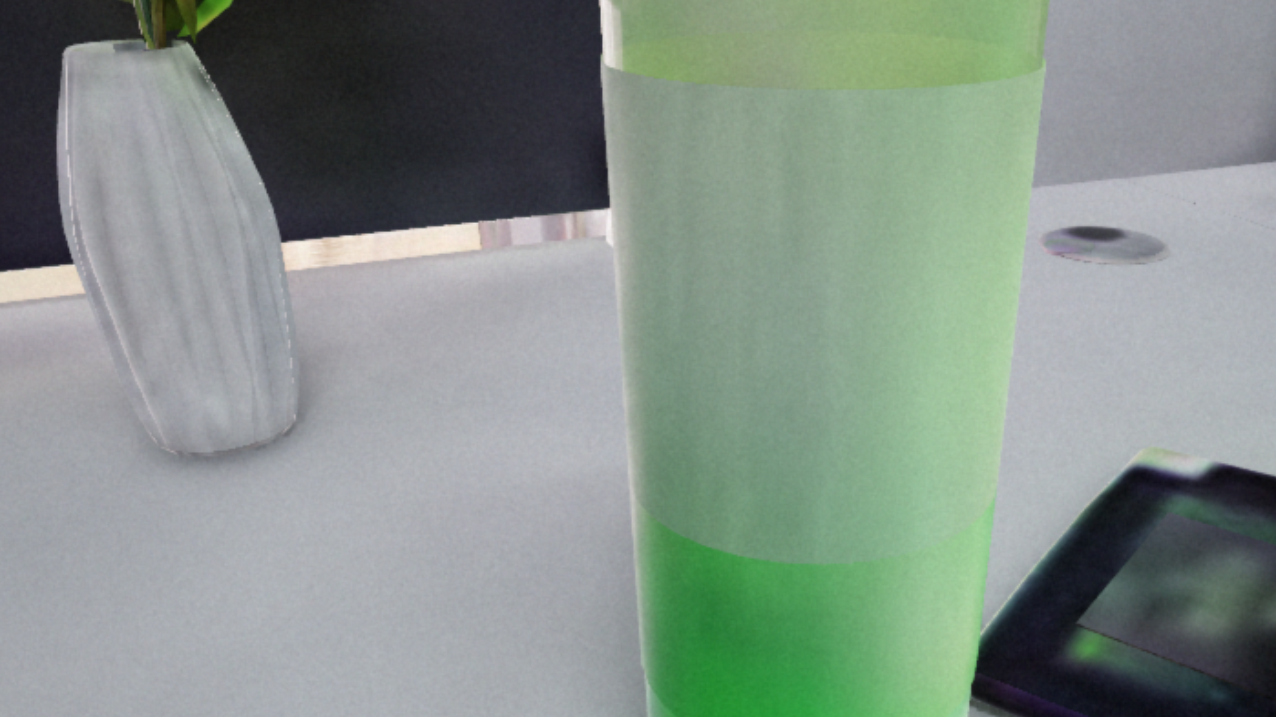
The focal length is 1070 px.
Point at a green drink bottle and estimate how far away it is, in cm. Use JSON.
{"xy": [769, 194], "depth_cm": 13.1}
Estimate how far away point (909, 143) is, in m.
0.129
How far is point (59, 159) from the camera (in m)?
0.325
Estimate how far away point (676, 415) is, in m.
0.153
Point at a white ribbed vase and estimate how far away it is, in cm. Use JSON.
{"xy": [157, 196], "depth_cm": 32.0}
